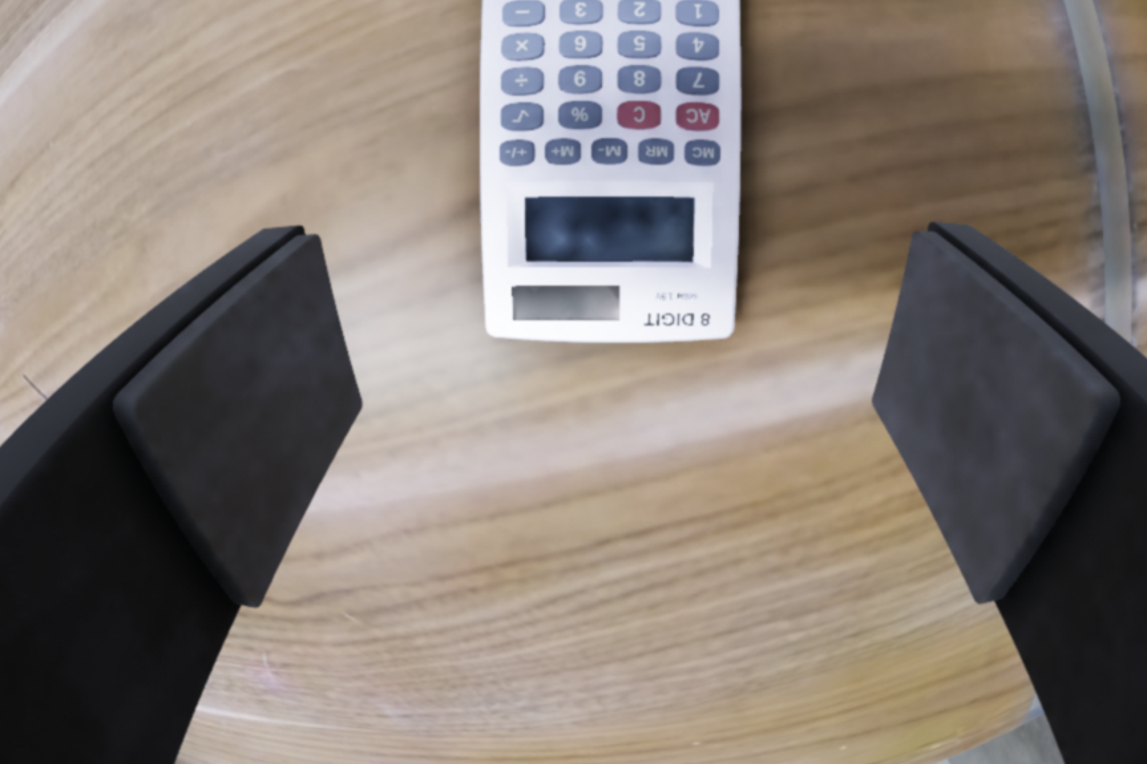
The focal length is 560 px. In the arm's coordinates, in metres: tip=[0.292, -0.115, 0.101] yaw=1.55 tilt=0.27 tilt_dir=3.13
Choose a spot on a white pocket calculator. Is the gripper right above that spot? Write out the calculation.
White pocket calculator: at (594, 195)
Going straight down, the gripper lands at: (617, 266)
Error right in the picture ≈ -0.004 m
Error up in the picture ≈ 0.015 m
Picture right, in the arm's axes = (cos(yaw), sin(yaw)) = (cos(1.55), sin(1.55)) = (0.021, 1.000)
Picture up, in the arm's axes = (-sin(yaw), cos(yaw)) = (-1.000, 0.021)
Move = error right × picture right + error up × picture up = -0.004 × (0.021, 1.000) + 0.015 × (-1.000, 0.021) = (-0.015, -0.004) m
Target = tip + move = (0.292, -0.115) + (-0.015, -0.004) = (0.277, -0.119) m
Distance to move = √((-0.015)² + (-0.004)²) = 0.016 m
Lined up (within 0.02 m)? 0.016 < 0.02, so yes
